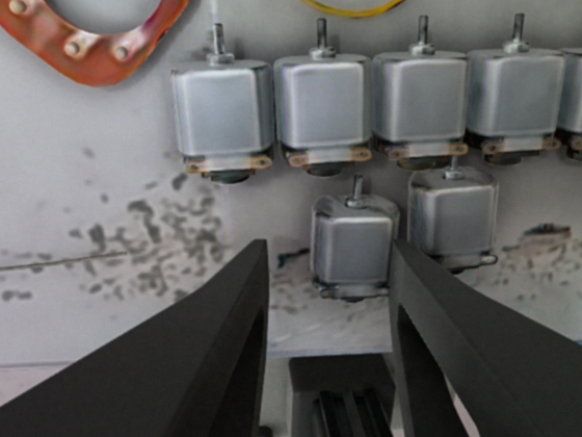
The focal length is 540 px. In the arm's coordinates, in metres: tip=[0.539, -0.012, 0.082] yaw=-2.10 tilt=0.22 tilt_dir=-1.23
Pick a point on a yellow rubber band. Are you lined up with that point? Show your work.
Yellow rubber band: pixel (328, 10)
Spot straight below the gripper: (321, 243)
Error right in the picture: about 0.001 m
Error up in the picture: about 0.052 m
Picture right, in the arm's axes = (cos(yaw), sin(yaw)) = (cos(-2.10), sin(-2.10)) = (-0.505, -0.863)
Picture up, in the arm's axes = (-sin(yaw), cos(yaw)) = (0.863, -0.505)
Move = error right * picture right + error up * picture up = 0.001 * (-0.505, -0.863) + 0.052 * (0.863, -0.505) = (0.044, -0.027) m
New position = tip + move = (0.539, -0.012) + (0.044, -0.027) = (0.583, -0.039) m
Distance to move = sqrt(0.044^2 + (-0.027)^2) = 0.052 m
Lined up (within 0.02 m)? 0.052 >= 0.02, so no
